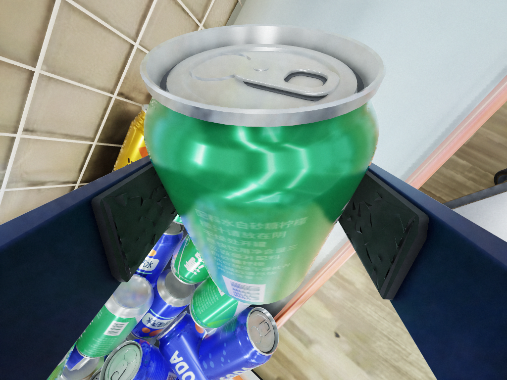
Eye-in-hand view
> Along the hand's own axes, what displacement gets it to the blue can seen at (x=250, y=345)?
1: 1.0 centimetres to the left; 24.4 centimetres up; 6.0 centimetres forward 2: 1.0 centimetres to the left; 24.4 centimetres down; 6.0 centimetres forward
2: 1.0 centimetres to the left; 24.4 centimetres down; 6.0 centimetres forward
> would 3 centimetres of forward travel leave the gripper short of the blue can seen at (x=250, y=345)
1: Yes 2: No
1: Yes
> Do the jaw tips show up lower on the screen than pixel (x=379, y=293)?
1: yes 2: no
2: no
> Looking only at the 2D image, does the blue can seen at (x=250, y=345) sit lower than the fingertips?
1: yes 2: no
1: yes
